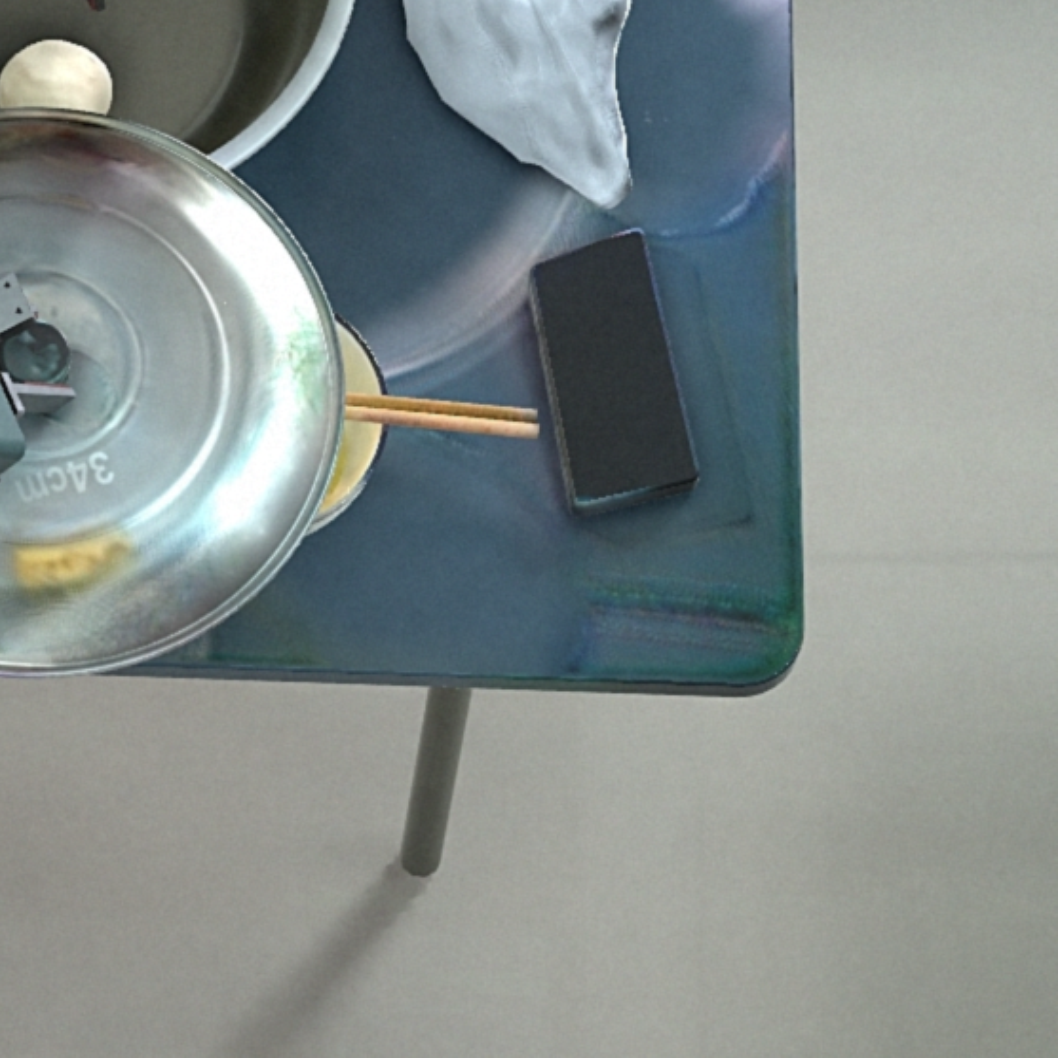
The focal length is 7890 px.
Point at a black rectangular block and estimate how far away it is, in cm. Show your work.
Pixel: (593, 418)
Endpoints: (547, 387), (672, 357)
Span in the image = √((672 − 547)² + (387 − 357)²) = 129 px
Real span ≈ 7.3 cm
Depth = focal length × real span / span in the image = 7890 × 7.3 / 129 = 446.5 cm
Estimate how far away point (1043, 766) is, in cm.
521.9
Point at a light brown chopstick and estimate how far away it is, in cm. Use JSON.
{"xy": [405, 416], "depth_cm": 436.6}
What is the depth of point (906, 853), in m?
5.193
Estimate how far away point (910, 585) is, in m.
5.267
